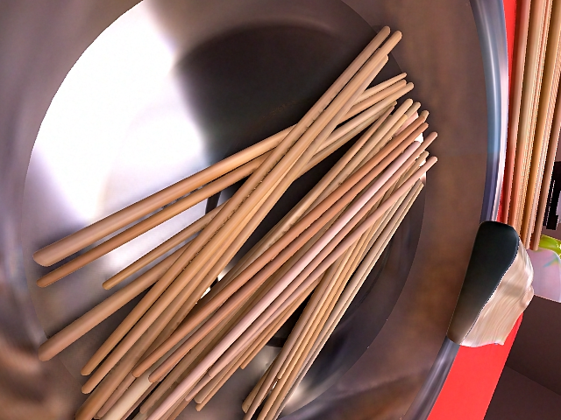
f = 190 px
- depth reading for the spot at pixel (220, 359): 106mm
- the single wooden chopstick at (287, 254) distance from viewpoint: 115mm
- the spot at pixel (367, 165) observed depth: 143mm
- closer to camera (the spot at pixel (241, 189) vs the spot at pixel (479, 309)): the spot at pixel (241, 189)
- the spot at pixel (551, 248) distance to camera: 313mm
- lens-to-spot at pixel (102, 329) distance: 92mm
